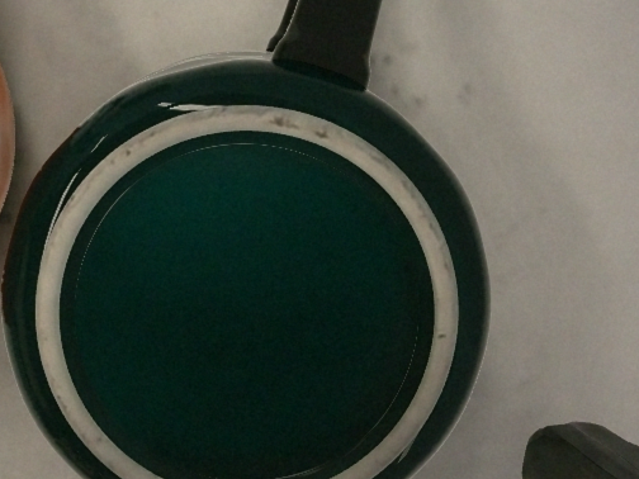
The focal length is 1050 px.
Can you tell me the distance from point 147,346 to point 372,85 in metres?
0.106

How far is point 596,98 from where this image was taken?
259 mm

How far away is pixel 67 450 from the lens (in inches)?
6.88

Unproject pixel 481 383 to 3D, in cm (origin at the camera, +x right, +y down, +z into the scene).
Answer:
(4.1, 3.6, 26.8)

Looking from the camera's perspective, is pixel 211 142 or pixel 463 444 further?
pixel 463 444

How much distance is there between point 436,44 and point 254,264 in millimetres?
103

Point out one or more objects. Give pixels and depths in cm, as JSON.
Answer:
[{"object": "dark green mug", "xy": [202, 200], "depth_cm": 17.1}]

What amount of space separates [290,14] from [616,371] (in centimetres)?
12.2

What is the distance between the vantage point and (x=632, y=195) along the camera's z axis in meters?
0.264

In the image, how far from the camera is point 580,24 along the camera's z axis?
0.256 meters

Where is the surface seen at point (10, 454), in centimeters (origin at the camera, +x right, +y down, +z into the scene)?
(-7.7, 5.4, 26.1)

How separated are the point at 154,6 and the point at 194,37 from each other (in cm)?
1.2

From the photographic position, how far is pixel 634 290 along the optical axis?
0.268m

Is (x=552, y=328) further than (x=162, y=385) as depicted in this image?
Yes

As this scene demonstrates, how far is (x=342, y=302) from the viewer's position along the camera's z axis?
0.175 metres

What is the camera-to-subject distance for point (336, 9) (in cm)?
17.7

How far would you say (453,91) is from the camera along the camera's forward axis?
10.09 inches

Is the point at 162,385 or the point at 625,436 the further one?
the point at 625,436
